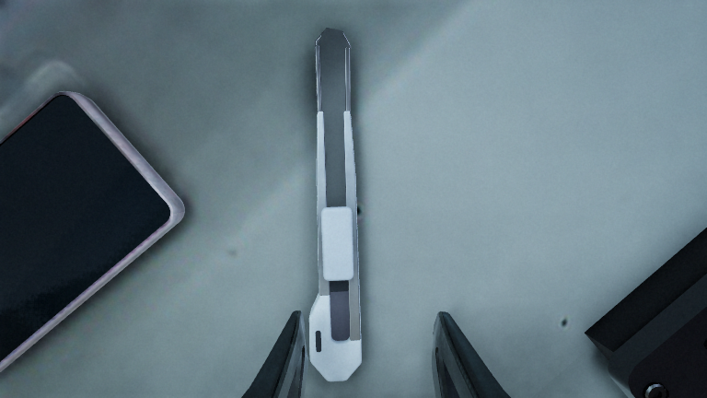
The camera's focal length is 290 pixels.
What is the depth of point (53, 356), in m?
0.147
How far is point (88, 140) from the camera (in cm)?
12.8
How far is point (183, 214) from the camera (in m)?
0.140
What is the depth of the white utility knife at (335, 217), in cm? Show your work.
Physical size ≈ 16.3 cm
Edges: (335, 29), (335, 381)
Size in the image = 381 - 29 = 352 px
Distance from the camera = focal length * physical size / size in the image = 290 * 16.3 / 352 = 13.4 cm
